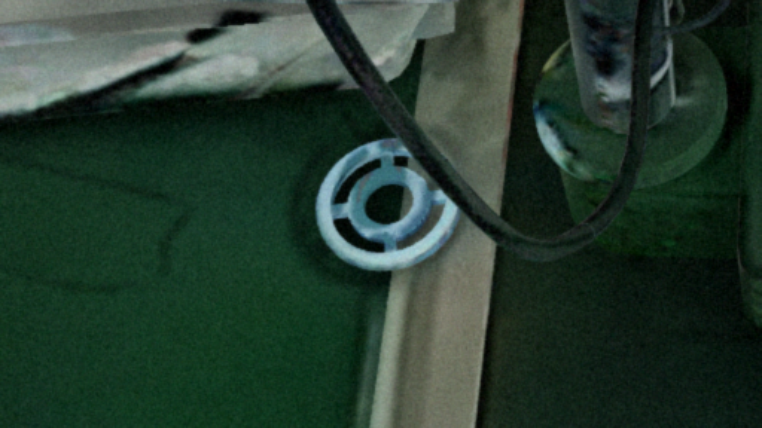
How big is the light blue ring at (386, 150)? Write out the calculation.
Actual size: about 4.1 cm
Edge pixels: (333, 252), (421, 176)
Apparent size = sqrt((421 - 333)^2 + (252 - 176)^2) = 116 px
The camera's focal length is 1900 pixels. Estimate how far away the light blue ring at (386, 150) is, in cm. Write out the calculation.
Depth = focal length * actual size / apparent size = 1900 * 4.1 / 116 = 67.2 cm
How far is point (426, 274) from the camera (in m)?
0.651
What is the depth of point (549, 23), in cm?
70.1
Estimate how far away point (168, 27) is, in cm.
64.5
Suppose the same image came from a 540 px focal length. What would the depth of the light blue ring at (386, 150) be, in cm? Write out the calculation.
Depth = focal length * actual size / apparent size = 540 * 4.1 / 116 = 19.1 cm
